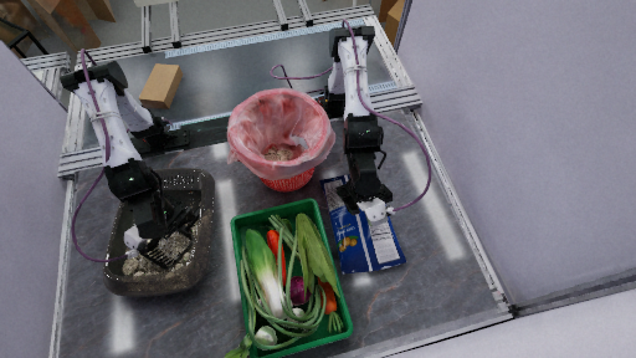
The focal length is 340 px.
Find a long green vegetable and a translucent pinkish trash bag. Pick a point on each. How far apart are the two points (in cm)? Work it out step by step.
Long green vegetable: at (312, 257), depth: about 82.9 cm
Translucent pinkish trash bag: at (288, 118), depth: about 98.7 cm
Offset in the image plane: about 37.9 cm
Depth offset = 98.7 - 82.9 = 15.8 cm
Total distance = sqrt(offset in the image plane^2 + depth offset^2) = sqrt(37.9^2 + 15.8^2) = 41.1 cm
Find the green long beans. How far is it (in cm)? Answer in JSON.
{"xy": [285, 230], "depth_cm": 91.9}
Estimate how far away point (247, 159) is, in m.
0.830
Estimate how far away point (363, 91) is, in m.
0.731
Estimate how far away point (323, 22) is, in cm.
144.9
